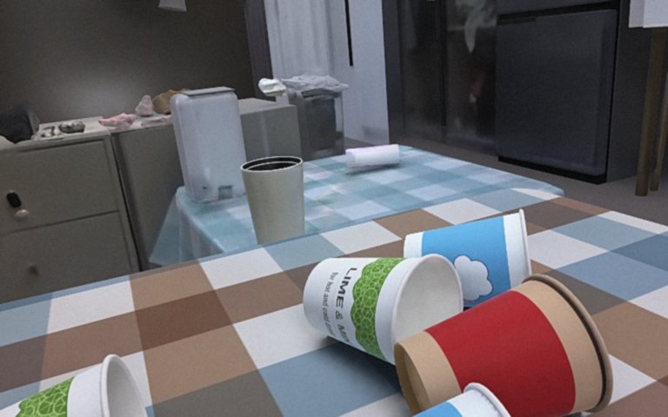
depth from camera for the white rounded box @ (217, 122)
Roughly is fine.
94cm

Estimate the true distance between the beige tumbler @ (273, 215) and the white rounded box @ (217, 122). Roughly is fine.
36cm

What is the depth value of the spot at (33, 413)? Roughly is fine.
20cm

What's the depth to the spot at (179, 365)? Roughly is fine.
33cm

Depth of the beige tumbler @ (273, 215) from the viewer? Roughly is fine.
65cm

